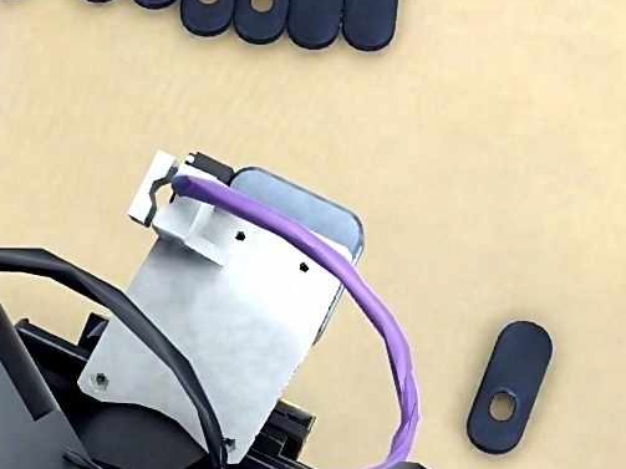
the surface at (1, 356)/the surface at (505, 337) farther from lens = surface at (505, 337)
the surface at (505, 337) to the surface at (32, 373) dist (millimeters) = 288
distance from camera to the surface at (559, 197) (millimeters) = 940
